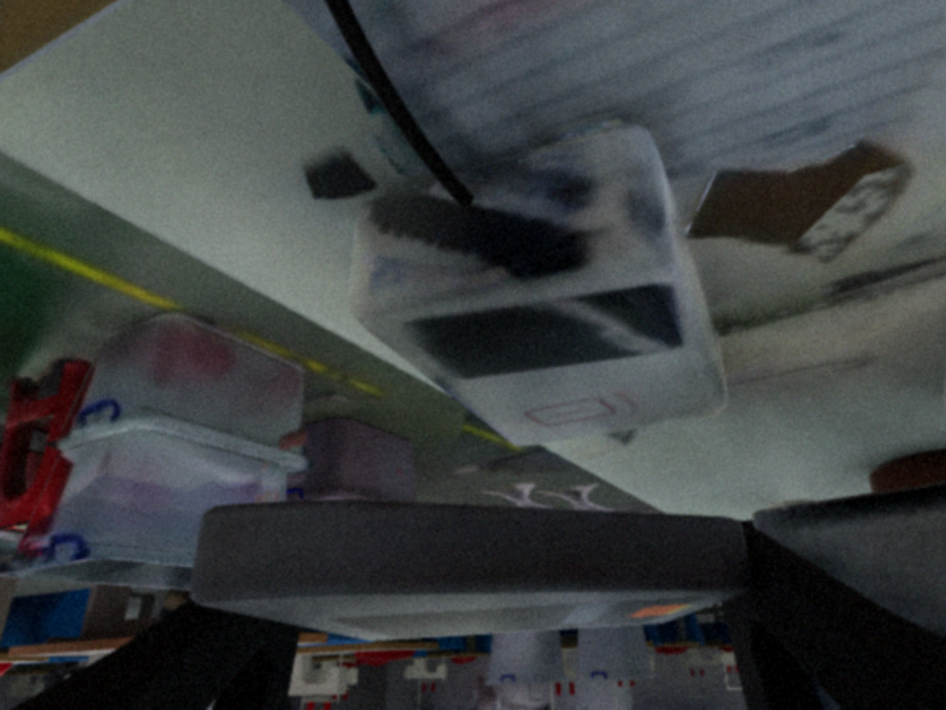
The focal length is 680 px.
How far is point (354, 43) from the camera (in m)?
0.110
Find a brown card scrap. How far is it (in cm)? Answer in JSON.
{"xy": [772, 211], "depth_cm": 16.9}
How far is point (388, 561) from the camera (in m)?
0.074
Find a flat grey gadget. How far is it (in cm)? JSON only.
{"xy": [416, 548], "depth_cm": 7.6}
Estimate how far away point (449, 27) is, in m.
0.117
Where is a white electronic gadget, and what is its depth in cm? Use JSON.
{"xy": [581, 255], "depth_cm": 12.8}
